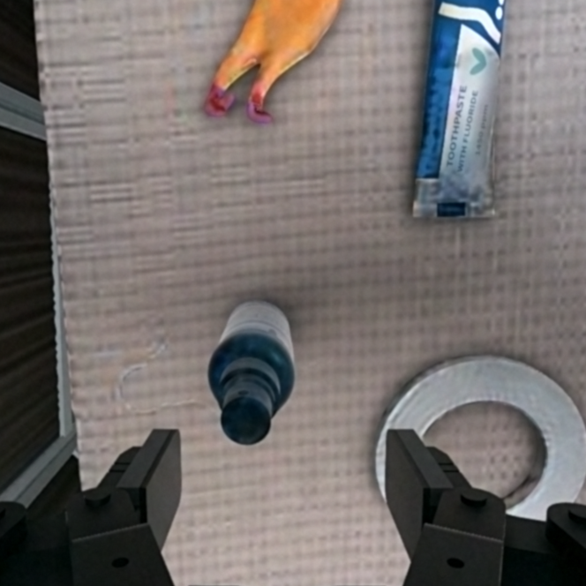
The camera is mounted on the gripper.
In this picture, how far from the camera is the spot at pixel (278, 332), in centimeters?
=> 25.9 cm
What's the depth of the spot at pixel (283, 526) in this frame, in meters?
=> 0.355 m
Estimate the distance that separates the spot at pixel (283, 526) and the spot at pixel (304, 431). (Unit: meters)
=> 0.068 m
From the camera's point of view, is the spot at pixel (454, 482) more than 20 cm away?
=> no
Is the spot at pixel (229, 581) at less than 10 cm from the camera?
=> no
